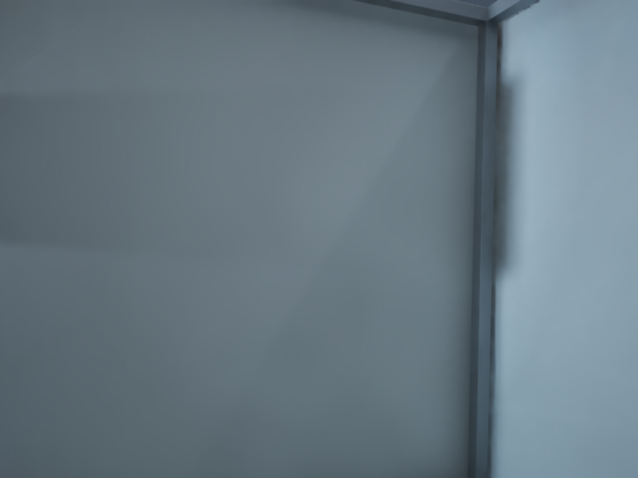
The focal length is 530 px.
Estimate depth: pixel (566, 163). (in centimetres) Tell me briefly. Maybe 93.1 cm.
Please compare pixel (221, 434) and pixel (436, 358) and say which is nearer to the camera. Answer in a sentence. The closer one is pixel (221, 434).
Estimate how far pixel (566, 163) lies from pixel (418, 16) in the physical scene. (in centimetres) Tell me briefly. roughly 43.1 cm
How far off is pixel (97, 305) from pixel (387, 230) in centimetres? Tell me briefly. Estimated: 54.6 cm.
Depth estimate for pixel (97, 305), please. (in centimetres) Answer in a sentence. That's 89.3 cm.
